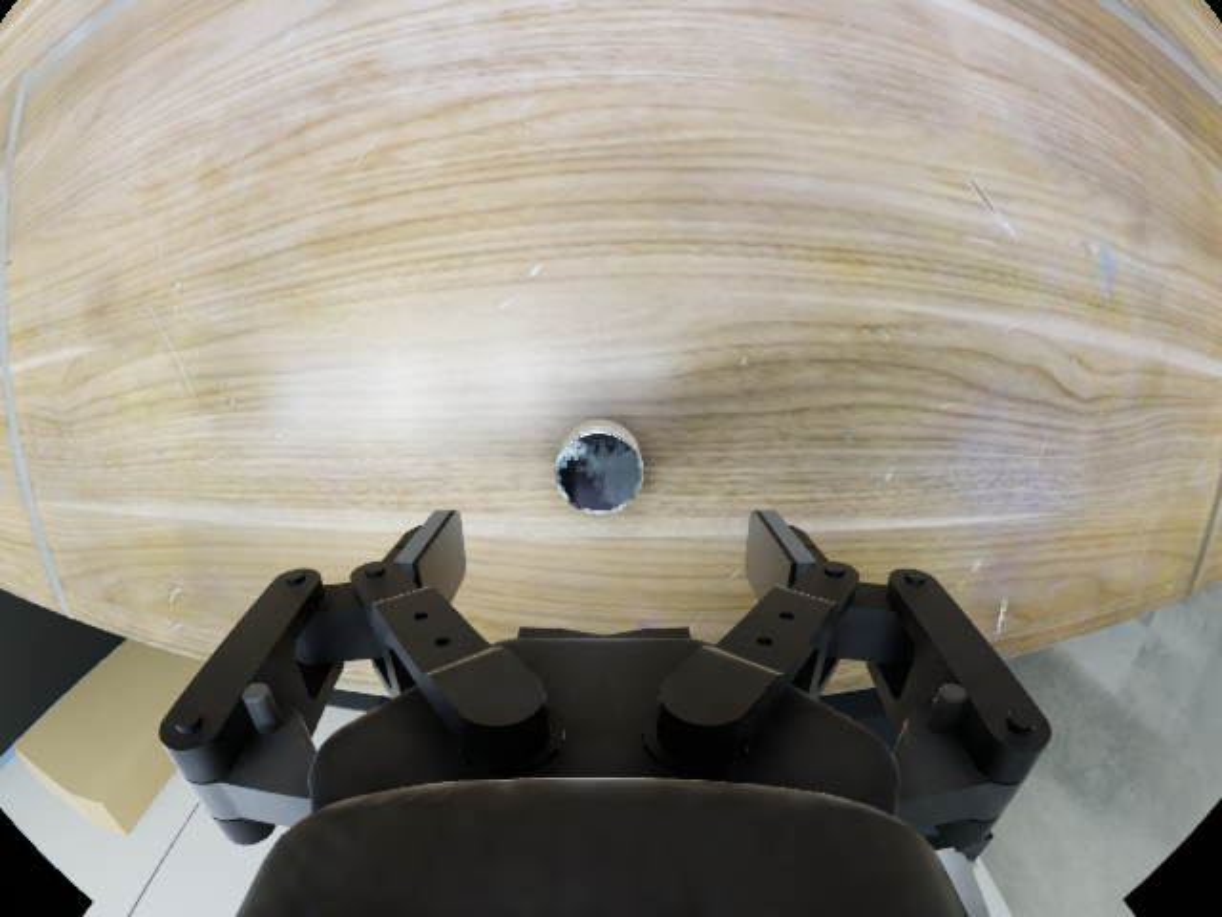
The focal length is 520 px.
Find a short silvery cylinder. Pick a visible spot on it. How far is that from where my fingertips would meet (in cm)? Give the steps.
Where the fingertips would meet: at (605, 533), depth ~ 15.6 cm
Short silvery cylinder: at (598, 470), depth ~ 20.3 cm
Ahead = object depth - fingertip depth = 20.3 - 15.6 = 4.7 cm
Right of the fingertips ~ -0.3 cm
Down from the fingertips ~ -1.8 cm
Total distance = sqrt(ahead**2 + right**2 + down**2) = sqrt(4.7**2 + (-0.3)**2 + (-1.8)**2) = 5.0 cm
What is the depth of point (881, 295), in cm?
20.1
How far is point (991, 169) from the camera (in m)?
0.18
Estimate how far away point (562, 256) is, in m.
0.20
